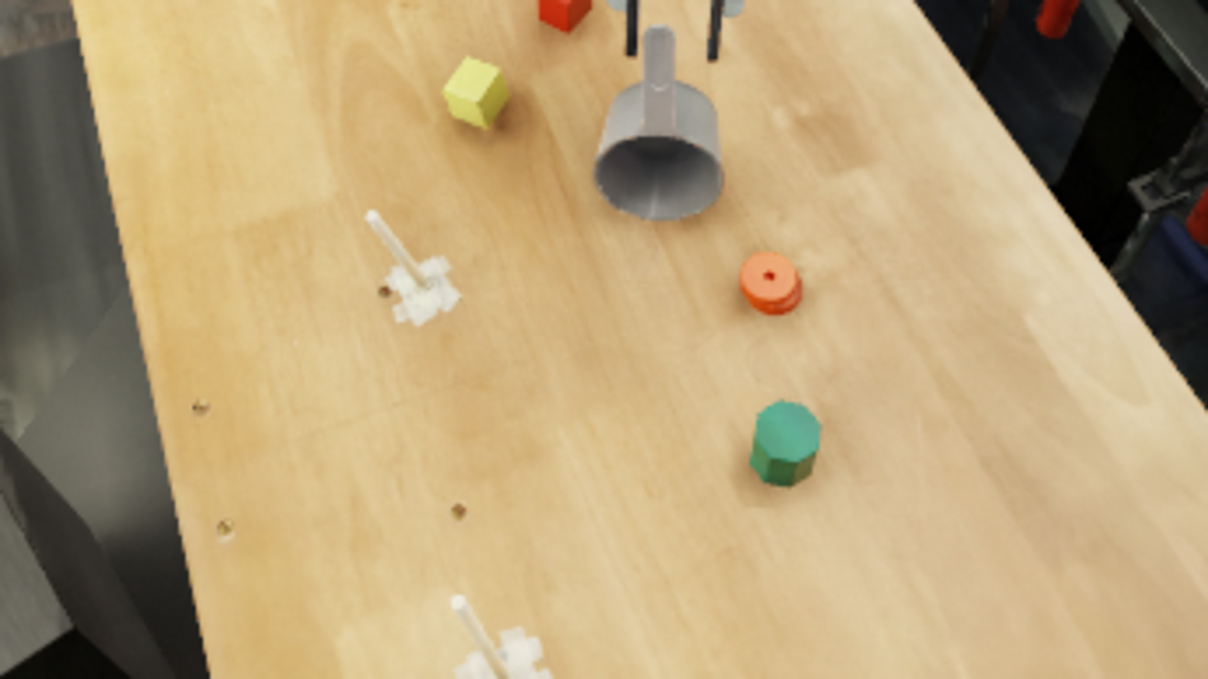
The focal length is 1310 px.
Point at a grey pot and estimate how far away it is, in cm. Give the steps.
Location: (667, 183)
Edges: (605, 122), (716, 122)
Size in the image = 716 - 605 = 111 px
Real size ≈ 7.2 cm
Depth = focal length × real size / size in the image = 1310 × 7.2 / 111 = 85.0 cm
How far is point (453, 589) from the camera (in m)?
0.74
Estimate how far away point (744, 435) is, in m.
0.80
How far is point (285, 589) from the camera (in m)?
0.74
